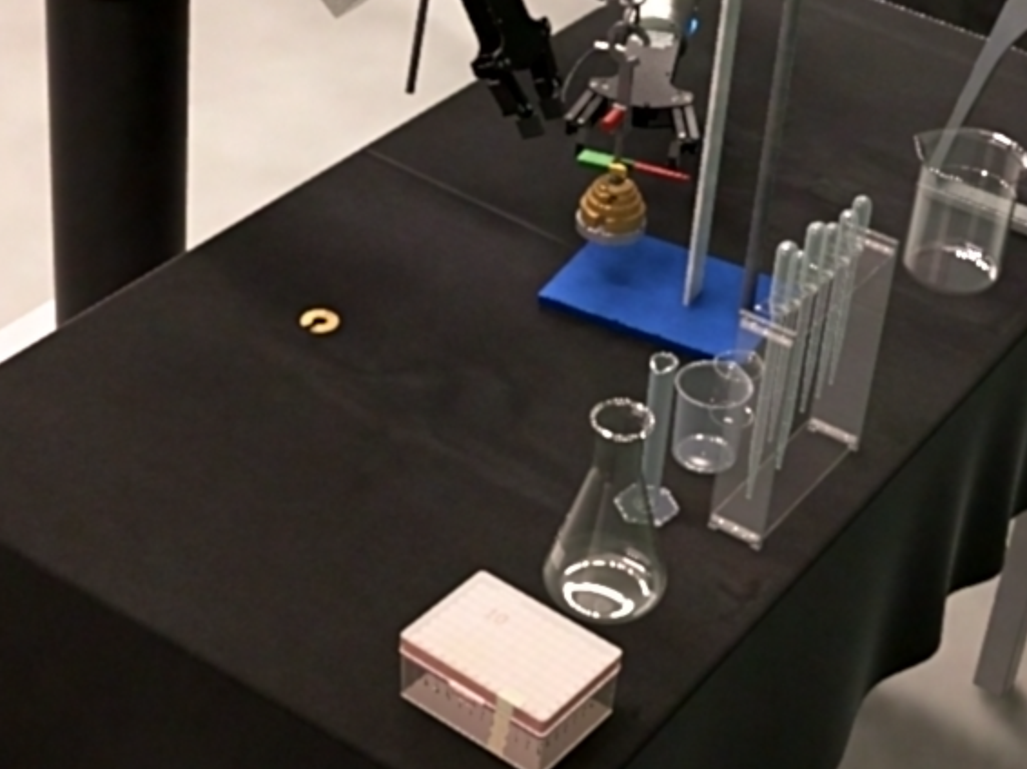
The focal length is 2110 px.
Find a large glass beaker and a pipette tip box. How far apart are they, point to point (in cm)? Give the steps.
Large glass beaker: at (975, 191), depth ≈ 170.2 cm
Pipette tip box: at (481, 644), depth ≈ 130.7 cm
Gap in the image plane ≈ 49.0 cm
Depth gap = 170.2 − 130.7 = 39.5 cm
Total distance = √(gap in the image plane² + depth gap²) = √(49.0² + 39.5²) = 62.9 cm
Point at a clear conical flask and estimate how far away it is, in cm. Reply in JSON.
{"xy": [586, 552], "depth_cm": 138.0}
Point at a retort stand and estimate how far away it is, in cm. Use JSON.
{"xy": [706, 289], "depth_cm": 172.2}
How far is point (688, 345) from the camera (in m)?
1.66
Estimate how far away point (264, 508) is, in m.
1.47
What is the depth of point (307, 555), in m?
1.44
